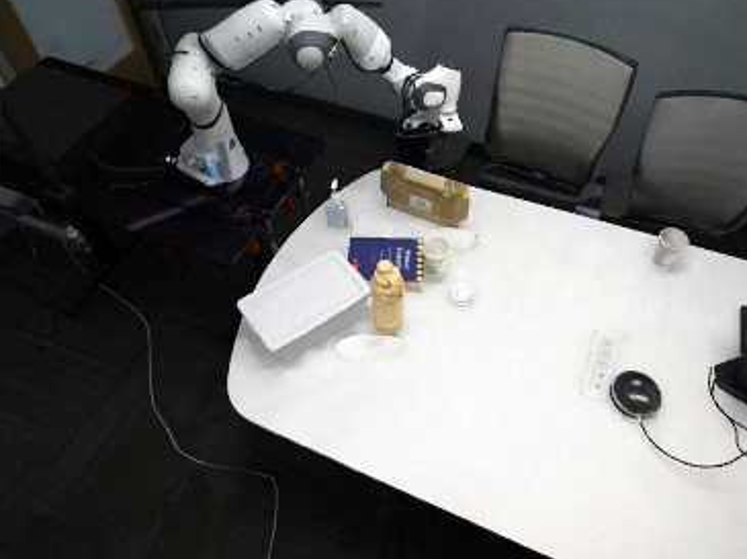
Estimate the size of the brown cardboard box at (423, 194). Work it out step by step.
Real size ≈ 31.1 cm
Edges: (381, 180), (468, 210)
Size in the image = √((468 − 381)² + (210 − 180)²) = 92 px
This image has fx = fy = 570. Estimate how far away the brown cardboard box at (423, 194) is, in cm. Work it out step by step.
Distance = focal length × real size / size in the image = 570 × 31.1 / 92 = 192.7 cm
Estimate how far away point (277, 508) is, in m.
2.092
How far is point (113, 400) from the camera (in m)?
2.322
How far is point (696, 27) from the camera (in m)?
2.348
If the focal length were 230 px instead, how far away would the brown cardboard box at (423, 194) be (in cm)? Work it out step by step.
Distance = focal length × real size / size in the image = 230 × 31.1 / 92 = 77.8 cm
